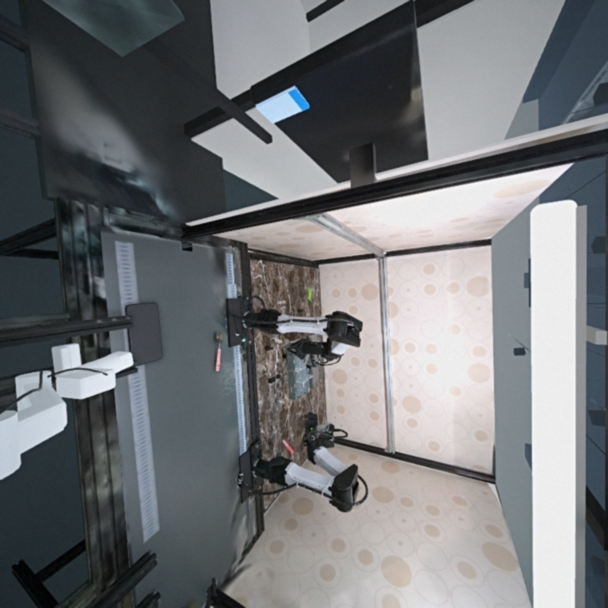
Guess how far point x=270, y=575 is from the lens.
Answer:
Roughly 939 millimetres from the viewpoint.
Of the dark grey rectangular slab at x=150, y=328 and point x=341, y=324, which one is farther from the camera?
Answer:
Farther: point x=341, y=324
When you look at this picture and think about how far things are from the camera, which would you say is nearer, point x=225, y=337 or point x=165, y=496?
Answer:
Point x=165, y=496 sits closer.
